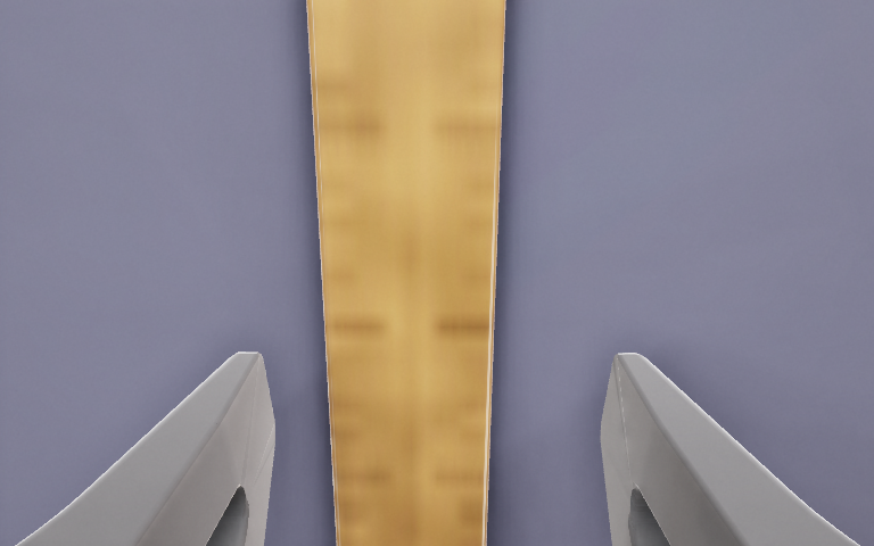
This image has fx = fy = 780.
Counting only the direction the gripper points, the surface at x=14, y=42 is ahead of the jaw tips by three centimetres.
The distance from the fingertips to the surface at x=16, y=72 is seven centimetres.
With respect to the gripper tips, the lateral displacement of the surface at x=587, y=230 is two centimetres to the right.
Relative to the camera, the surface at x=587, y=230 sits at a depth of eleven centimetres.
